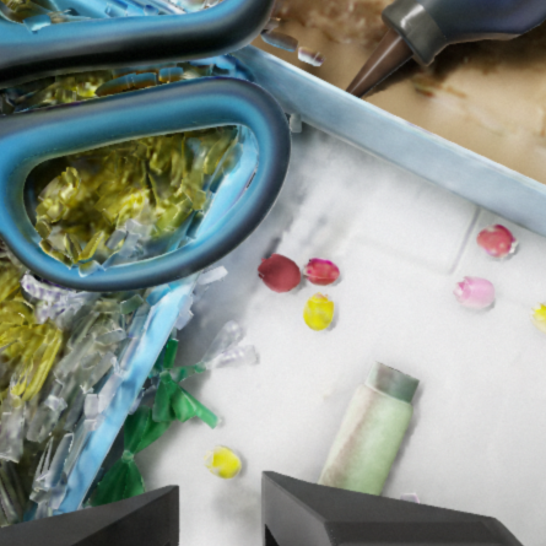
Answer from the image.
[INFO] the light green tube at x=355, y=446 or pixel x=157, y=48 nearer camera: pixel x=157, y=48
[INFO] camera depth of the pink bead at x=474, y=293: 132mm
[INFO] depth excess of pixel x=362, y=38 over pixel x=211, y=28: 36mm
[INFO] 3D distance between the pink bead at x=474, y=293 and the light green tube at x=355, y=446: 53mm
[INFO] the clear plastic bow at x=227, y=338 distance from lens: 133mm
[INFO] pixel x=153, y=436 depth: 130mm
